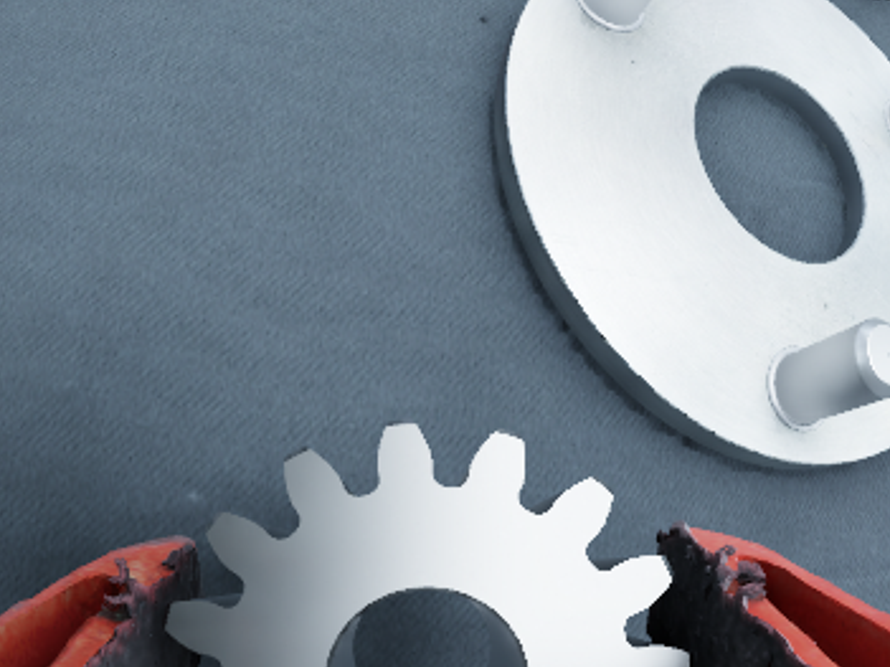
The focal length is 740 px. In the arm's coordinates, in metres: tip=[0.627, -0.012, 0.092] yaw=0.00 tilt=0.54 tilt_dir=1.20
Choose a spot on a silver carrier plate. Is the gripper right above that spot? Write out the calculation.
Silver carrier plate: pixel (693, 348)
Spot straight below the gripper: (358, 594)
Error right in the picture ≈ 0.060 m
Error up in the picture ≈ 0.042 m
Picture right, in the arm's axes = (cos(yaw), sin(yaw)) = (cos(0.00), sin(0.00)) = (1.000, 0.000)
Picture up, in the arm's axes = (-sin(yaw), cos(yaw)) = (0.000, 1.000)
Move = error right × picture right + error up × picture up = 0.060 × (1.000, 0.000) + 0.042 × (0.000, 1.000) = (0.060, 0.042) m
Target = tip + move = (0.627, -0.012) + (0.060, 0.042) = (0.687, 0.030) m
Length of the move = √(0.060² + 0.042²) = 0.073 m
Lined up (within 0.02 m)? 0.073 ≥ 0.02, so no
